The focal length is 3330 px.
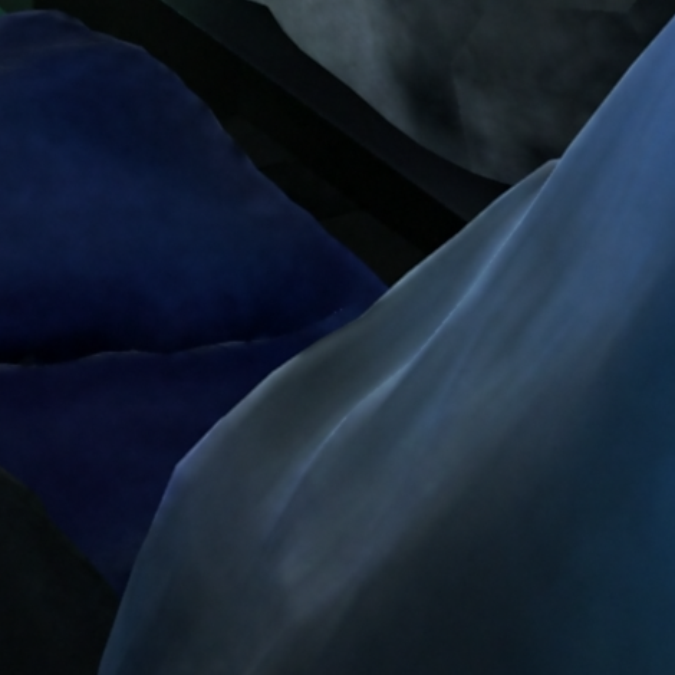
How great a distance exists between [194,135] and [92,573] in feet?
0.536

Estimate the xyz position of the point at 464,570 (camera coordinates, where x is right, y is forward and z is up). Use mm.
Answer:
(10, 257, -18)

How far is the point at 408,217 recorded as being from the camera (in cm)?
64.7

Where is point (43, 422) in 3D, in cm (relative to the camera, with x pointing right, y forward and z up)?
(-4.6, 52.2, -1.3)

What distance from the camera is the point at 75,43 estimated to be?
60.0 centimetres

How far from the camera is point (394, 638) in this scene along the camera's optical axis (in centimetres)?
26.2

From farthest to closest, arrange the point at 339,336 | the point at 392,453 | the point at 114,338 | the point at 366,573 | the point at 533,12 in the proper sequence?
1. the point at 114,338
2. the point at 533,12
3. the point at 339,336
4. the point at 392,453
5. the point at 366,573

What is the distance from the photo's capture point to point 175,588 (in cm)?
33.6

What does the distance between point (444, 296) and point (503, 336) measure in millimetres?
41

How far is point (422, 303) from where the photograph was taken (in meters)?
0.324

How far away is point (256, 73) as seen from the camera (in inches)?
26.80

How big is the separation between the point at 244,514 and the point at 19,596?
0.291 ft

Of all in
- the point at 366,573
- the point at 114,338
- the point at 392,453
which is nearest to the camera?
the point at 366,573

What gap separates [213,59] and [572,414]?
0.435m

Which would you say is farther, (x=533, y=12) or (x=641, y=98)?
(x=533, y=12)

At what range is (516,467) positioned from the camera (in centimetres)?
25.8

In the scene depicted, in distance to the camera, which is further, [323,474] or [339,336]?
[339,336]

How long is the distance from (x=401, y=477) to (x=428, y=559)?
0.023m

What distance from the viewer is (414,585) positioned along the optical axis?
10.34 inches

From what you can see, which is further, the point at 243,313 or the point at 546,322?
the point at 243,313

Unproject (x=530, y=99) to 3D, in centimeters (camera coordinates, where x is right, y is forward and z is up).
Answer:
(2.9, 50.9, 3.6)

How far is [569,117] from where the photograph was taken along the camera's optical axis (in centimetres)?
50.8

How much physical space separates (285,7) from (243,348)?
0.057 metres
